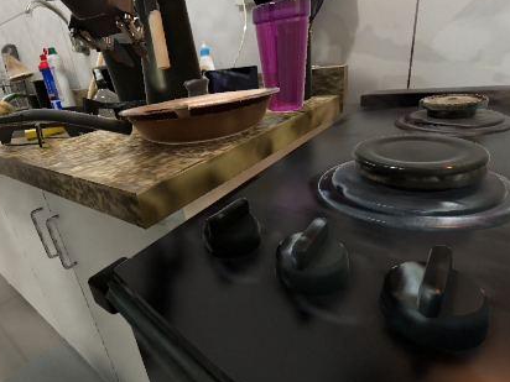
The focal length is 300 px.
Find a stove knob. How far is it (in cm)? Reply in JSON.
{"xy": [305, 251], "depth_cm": 17.0}
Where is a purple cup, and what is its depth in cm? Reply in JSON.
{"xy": [282, 38], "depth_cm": 51.8}
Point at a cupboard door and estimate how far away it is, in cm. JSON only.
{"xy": [8, 239], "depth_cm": 109.9}
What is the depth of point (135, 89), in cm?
83.5
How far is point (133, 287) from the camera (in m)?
0.203
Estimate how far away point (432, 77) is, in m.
0.575
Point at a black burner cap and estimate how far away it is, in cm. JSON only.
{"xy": [397, 156], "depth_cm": 25.8}
